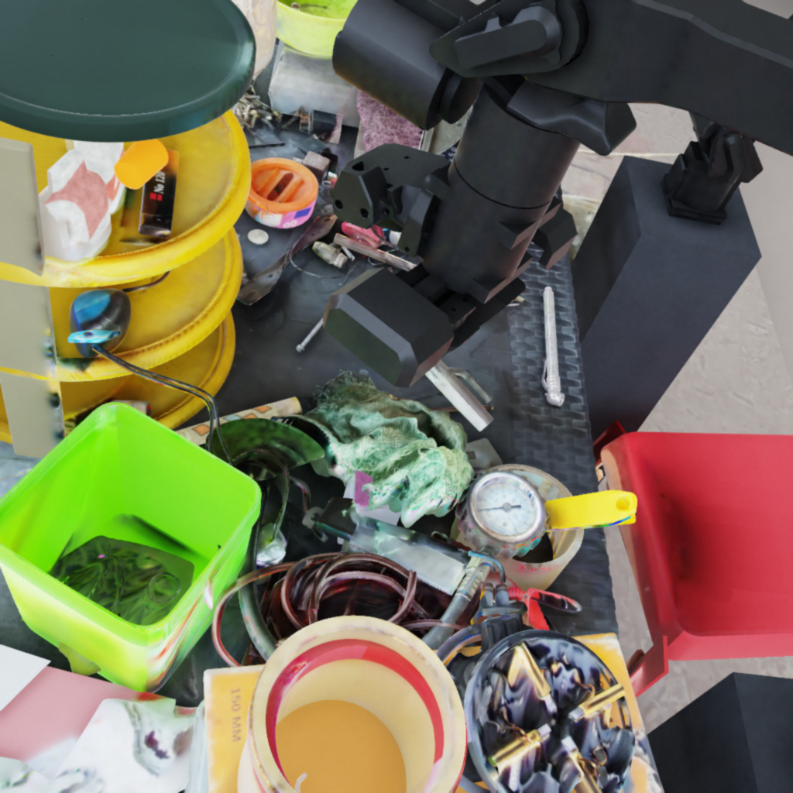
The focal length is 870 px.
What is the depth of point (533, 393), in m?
0.757
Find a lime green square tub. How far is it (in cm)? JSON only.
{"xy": [125, 557], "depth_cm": 55.4}
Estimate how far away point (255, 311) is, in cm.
75.6
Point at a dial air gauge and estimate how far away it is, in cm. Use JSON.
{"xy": [516, 526], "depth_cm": 58.7}
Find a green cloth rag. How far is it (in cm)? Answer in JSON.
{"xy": [386, 435], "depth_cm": 63.1}
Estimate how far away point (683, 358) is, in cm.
109.0
